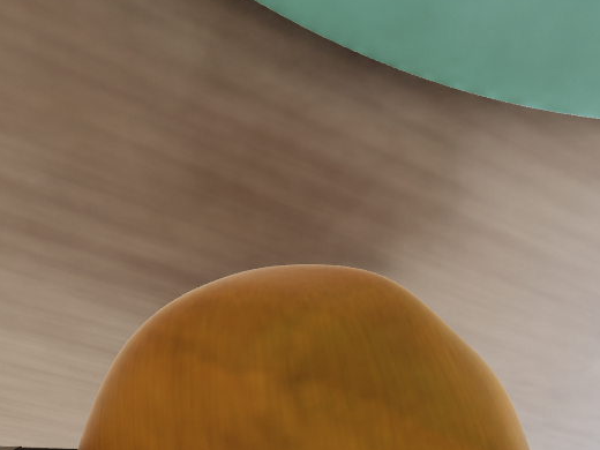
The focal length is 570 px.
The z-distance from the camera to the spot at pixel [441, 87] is 93mm.
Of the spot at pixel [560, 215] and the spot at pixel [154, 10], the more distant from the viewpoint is the spot at pixel [560, 215].
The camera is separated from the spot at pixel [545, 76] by 74mm.
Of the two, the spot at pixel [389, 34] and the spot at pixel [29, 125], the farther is the spot at pixel [29, 125].
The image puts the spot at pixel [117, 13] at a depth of 83mm.
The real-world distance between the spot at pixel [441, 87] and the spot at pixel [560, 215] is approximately 42mm.
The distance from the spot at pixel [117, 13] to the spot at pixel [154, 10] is 6mm.
